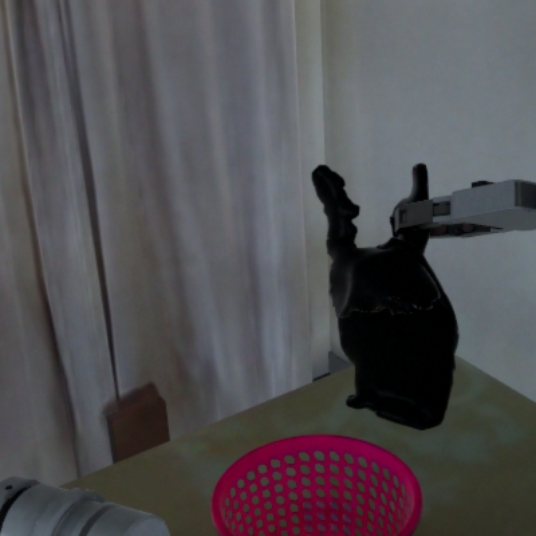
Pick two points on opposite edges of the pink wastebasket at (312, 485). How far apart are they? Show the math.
Real span ~ 27.6 cm
Endpoints: (216, 485), (419, 485)
Apparent span = 419 - 216 = 203 px
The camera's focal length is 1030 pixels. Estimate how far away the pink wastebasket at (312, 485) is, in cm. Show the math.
Distance = focal length * real span / apparent span = 1030 * 27.6 / 203 = 140.0 cm
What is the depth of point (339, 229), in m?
1.651
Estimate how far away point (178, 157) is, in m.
2.643
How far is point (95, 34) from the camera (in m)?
2.350
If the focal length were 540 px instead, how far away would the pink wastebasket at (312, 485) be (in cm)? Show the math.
Distance = focal length * real span / apparent span = 540 * 27.6 / 203 = 73.4 cm
